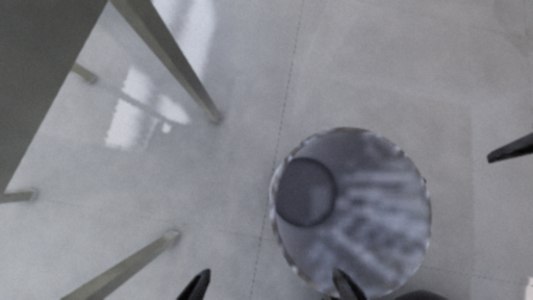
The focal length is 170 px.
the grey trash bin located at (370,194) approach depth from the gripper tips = 214 mm.
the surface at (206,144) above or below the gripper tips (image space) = Above.
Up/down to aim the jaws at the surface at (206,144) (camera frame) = Up.
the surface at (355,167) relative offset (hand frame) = 184 mm to the right / 43 mm up / 234 mm forward.
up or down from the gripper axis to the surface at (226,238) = Down.
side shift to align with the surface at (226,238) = 108 mm to the left.
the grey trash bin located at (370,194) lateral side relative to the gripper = Right.
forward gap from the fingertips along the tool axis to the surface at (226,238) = 304 mm.
